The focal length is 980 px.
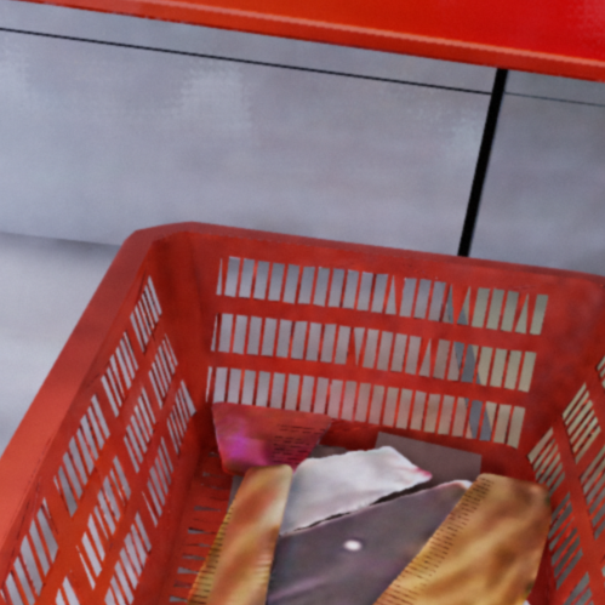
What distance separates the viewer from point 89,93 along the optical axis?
738 mm

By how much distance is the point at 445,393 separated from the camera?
56.8cm

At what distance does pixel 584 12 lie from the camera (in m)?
0.203

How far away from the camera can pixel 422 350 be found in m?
0.564

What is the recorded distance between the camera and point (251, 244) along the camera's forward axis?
55.6cm

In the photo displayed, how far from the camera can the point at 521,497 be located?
1.669 feet

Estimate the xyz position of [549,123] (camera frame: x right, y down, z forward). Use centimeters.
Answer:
(18.6, -13.4, 73.7)

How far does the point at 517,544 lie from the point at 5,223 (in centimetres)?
49.6

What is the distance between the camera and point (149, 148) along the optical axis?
756 millimetres

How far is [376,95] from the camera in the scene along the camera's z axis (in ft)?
2.399

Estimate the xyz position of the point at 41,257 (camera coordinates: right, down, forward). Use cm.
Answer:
(-20.0, -3.4, 76.2)

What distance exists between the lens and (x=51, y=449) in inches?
14.65

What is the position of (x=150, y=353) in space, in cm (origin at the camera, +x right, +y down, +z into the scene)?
(-7.8, 2.6, 50.8)
